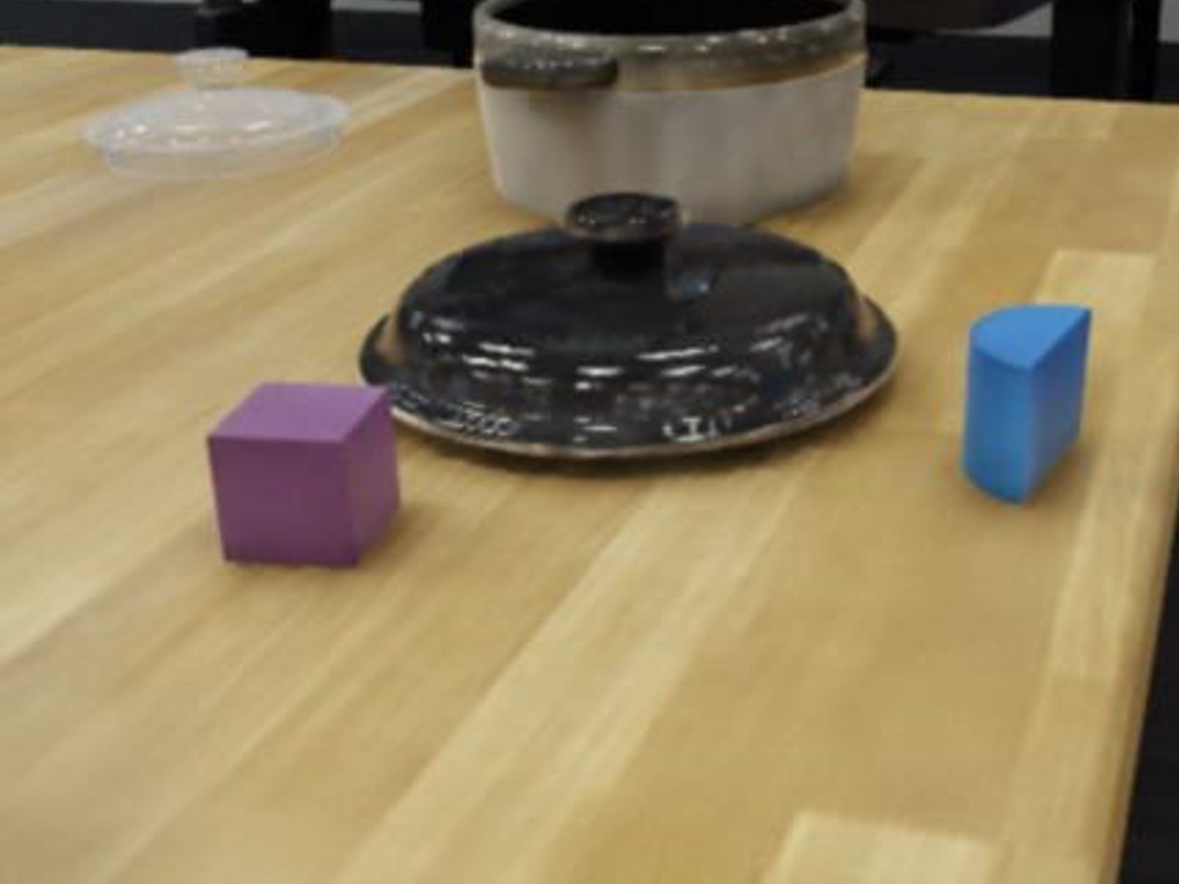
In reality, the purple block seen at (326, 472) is 3.6 centimeters wide.
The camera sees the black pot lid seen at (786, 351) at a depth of 33.8 centimeters.
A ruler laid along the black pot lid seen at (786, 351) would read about 11.9 centimeters.
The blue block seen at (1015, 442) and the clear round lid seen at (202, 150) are 33.6 centimeters apart.
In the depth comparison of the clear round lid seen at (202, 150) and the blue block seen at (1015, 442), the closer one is the blue block.
